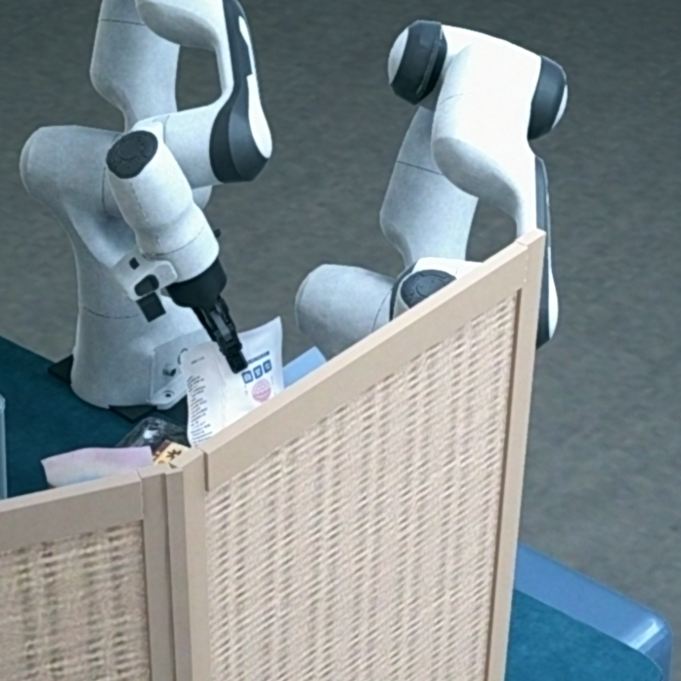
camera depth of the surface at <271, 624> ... 3.4 meters
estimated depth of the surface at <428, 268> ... 4.0 meters
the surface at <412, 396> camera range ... 3.4 meters
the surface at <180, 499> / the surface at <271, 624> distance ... 0.3 meters
